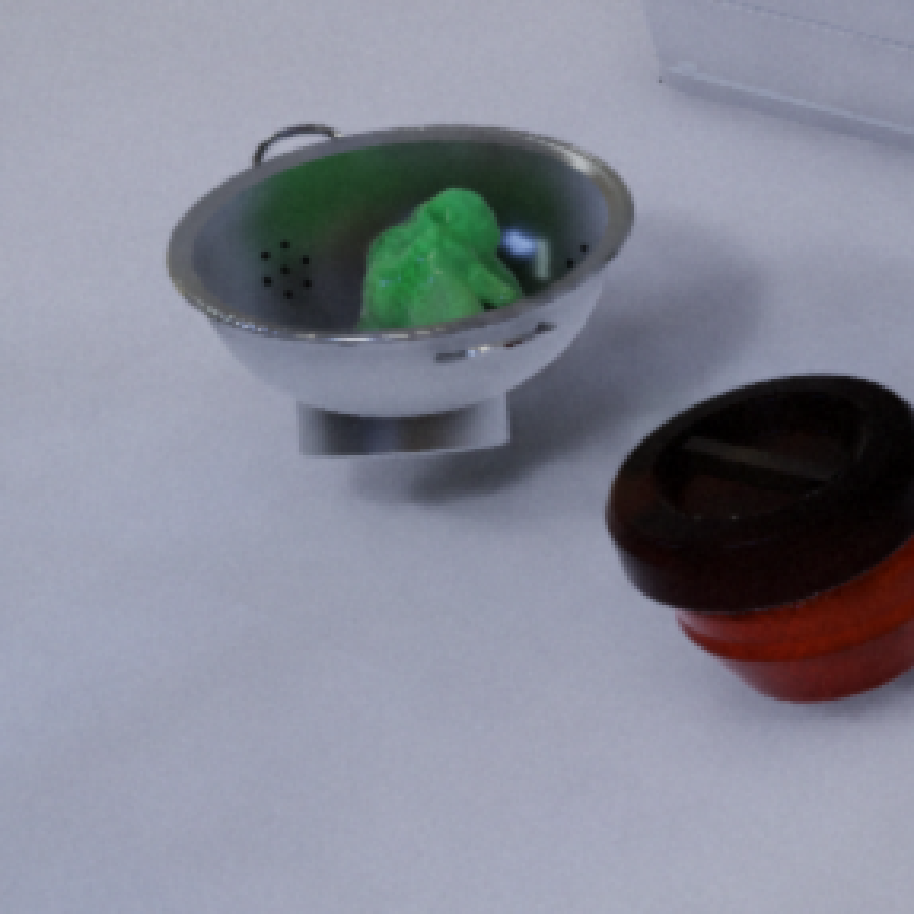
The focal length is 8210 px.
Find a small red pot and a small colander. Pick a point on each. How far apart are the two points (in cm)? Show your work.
Small red pot: at (858, 638), depth ~ 166.6 cm
Small colander: at (450, 396), depth ~ 175.4 cm
Offset across the image ~ 10.1 cm
Depth offset = 175.4 - 166.6 = 8.8 cm
Straight-line distance = sqrt(offset across the image**2 + depth offset**2) = sqrt(10.1**2 + 8.8**2) = 13.4 cm
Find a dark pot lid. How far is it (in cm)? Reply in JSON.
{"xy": [778, 520], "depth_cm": 165.6}
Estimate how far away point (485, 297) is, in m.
1.772
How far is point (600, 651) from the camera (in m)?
1.726
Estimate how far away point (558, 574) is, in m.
1.758
